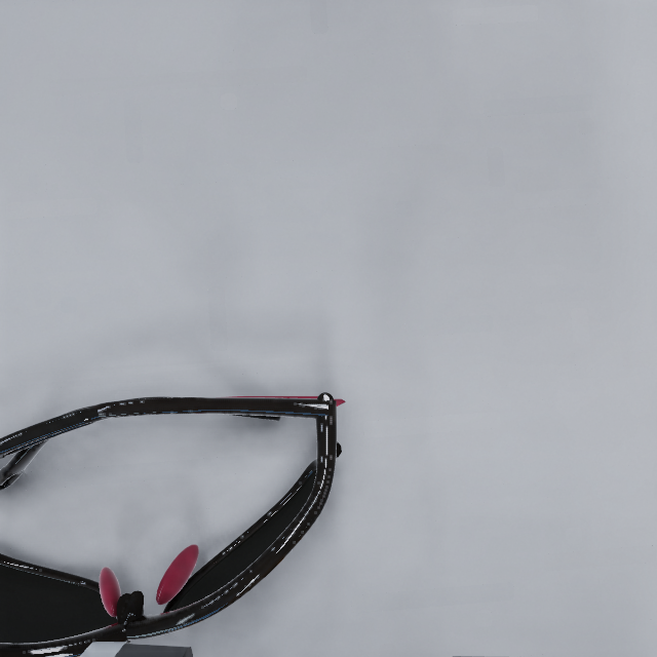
Input: Does the robot need to move its hand up or down, as its camera sees things, to point at the spot at (648, 237)?
Output: up
Input: Which is closer to the manipulator's fingertips, the spot at (591, 65) or the spot at (434, 187)?
Output: the spot at (434, 187)
Input: After going 5 in forward, am I still short of the spot at (648, 237)? (yes/no)
Output: no
Input: The spot at (648, 237), left or right of the fingertips, and how much?
Output: right: 4.3 in
